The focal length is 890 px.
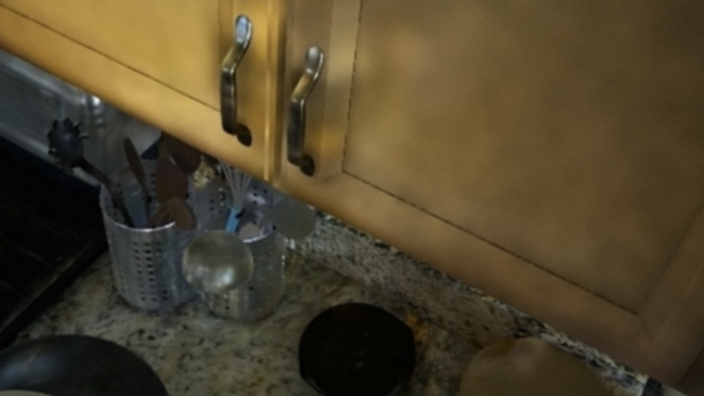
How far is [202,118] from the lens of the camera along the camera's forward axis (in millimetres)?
724

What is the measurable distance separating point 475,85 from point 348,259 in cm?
73.2

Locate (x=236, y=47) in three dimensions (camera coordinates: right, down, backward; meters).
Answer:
(-0.082, -0.107, -0.631)

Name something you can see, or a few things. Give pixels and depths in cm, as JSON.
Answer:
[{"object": "serving spoon", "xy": [291, 211], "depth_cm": 103.7}, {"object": "grate", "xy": [44, 284], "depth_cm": 121.8}, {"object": "silver ladle", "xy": [212, 253], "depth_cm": 100.8}, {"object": "small black skillet", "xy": [347, 352], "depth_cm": 121.2}, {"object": "dark utensil", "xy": [65, 142], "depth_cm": 108.5}, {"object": "dark wooden spoon", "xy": [133, 161], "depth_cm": 115.5}]

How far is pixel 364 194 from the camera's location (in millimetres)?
681

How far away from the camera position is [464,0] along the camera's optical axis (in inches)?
20.66

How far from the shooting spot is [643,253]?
57.8 cm

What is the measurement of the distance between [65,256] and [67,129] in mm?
247

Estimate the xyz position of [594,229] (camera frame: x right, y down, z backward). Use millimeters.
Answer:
(160, 21, -587)

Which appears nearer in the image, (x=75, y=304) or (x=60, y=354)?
(x=60, y=354)

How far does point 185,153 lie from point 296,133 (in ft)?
1.655

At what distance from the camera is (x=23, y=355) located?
103.8 centimetres

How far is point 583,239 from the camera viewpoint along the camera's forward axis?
59.8 centimetres

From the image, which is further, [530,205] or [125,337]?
[125,337]

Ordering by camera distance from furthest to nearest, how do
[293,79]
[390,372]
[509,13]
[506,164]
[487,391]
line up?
[390,372], [487,391], [293,79], [506,164], [509,13]

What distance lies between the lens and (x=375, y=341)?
1.228 m

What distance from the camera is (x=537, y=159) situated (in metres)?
0.573

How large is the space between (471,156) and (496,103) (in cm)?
5.2
